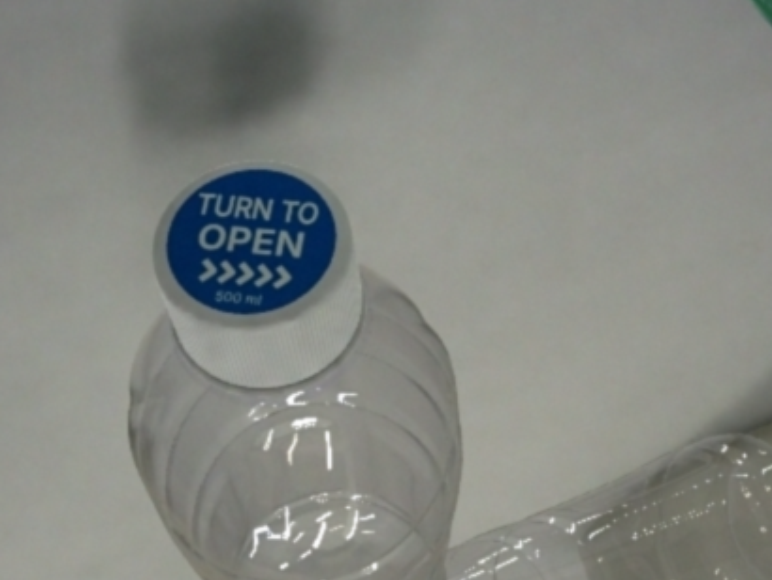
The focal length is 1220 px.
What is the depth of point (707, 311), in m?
0.34
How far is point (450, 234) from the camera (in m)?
0.26
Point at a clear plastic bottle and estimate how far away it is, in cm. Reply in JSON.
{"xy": [334, 503], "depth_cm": 20.4}
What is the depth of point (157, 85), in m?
0.19
